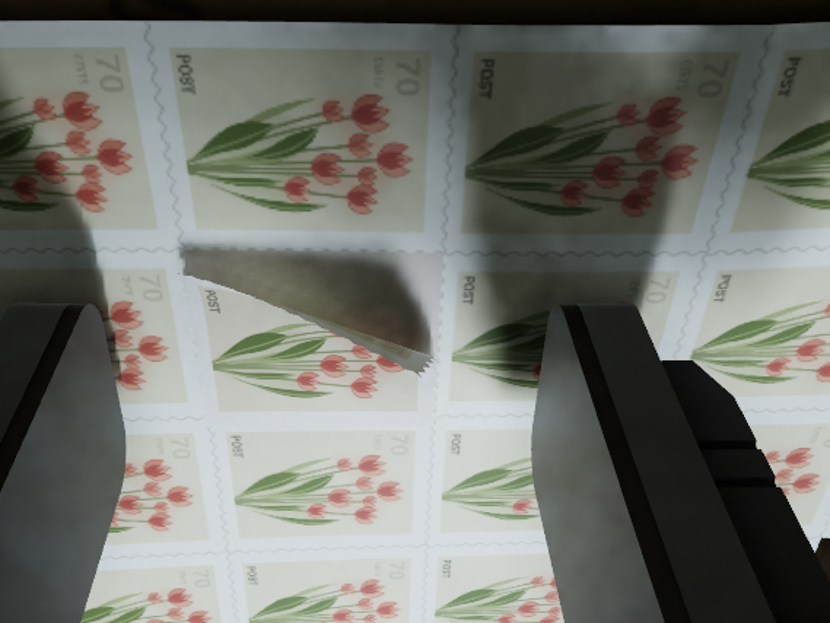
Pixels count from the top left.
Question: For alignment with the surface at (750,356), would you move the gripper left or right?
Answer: right

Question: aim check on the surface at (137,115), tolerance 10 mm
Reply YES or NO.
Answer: NO

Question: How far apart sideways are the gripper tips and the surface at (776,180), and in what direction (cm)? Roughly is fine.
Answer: right by 4

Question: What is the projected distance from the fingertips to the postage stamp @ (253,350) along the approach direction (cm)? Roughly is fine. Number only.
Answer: 1

